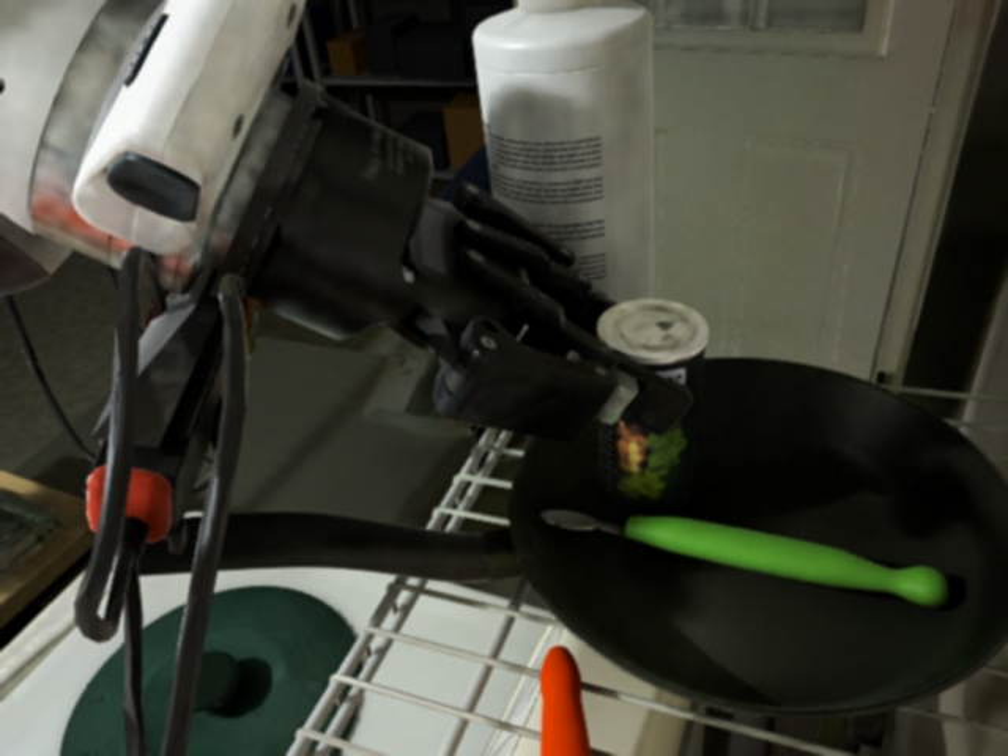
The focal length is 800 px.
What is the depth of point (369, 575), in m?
0.78
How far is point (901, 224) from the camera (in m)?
1.46
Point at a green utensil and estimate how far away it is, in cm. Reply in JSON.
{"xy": [903, 583], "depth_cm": 31.0}
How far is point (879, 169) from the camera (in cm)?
142.9
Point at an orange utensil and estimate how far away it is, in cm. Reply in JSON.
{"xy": [564, 723], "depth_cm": 28.8}
